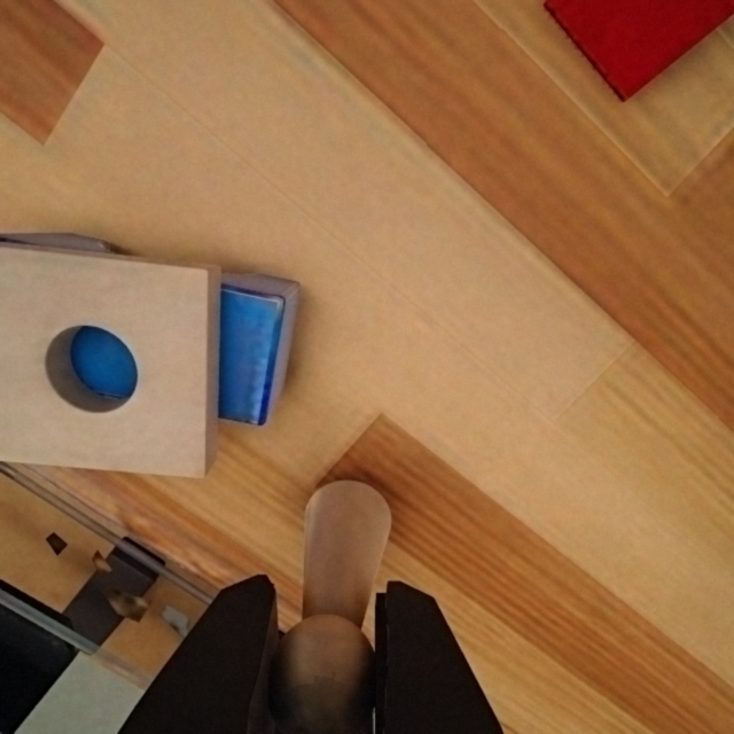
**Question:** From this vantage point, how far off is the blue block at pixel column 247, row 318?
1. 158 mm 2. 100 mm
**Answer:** 2

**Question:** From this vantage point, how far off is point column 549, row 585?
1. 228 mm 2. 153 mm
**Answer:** 2

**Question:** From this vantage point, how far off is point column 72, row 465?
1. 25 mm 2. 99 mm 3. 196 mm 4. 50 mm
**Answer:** 2

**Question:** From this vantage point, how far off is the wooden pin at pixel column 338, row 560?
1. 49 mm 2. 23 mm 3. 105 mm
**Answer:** 3

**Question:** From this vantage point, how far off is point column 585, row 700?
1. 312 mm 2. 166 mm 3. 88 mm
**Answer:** 2

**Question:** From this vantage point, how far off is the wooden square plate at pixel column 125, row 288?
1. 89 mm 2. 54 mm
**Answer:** 1

